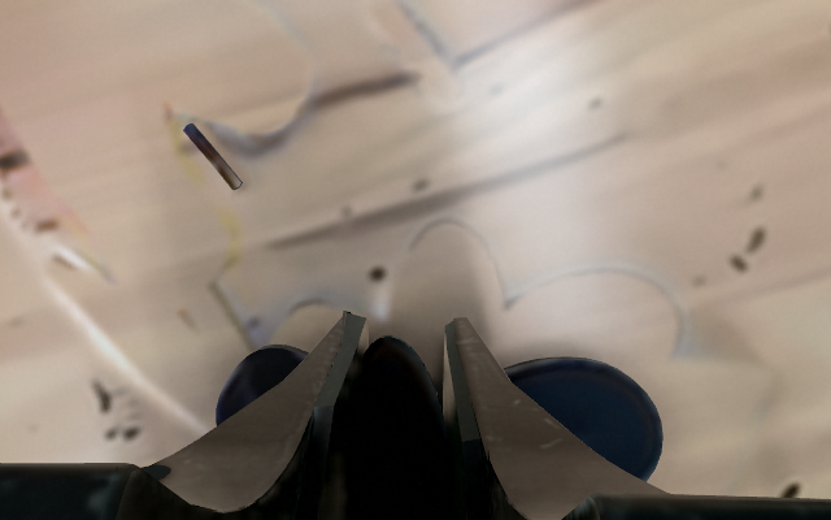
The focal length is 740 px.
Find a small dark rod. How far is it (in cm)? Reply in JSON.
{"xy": [218, 163], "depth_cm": 15.5}
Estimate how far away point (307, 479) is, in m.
0.092
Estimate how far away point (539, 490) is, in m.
0.072
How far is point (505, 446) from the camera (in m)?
0.087
